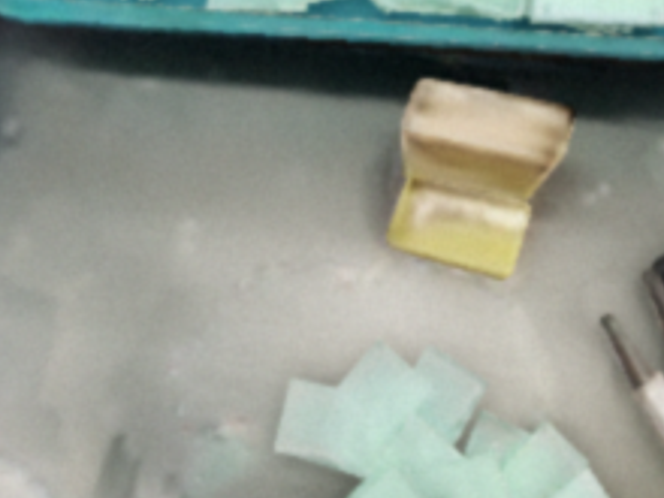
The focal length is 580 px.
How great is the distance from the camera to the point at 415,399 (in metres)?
0.203

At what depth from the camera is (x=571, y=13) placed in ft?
0.618

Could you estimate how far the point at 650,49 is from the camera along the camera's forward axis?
0.167 m

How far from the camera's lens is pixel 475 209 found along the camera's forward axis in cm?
20.3
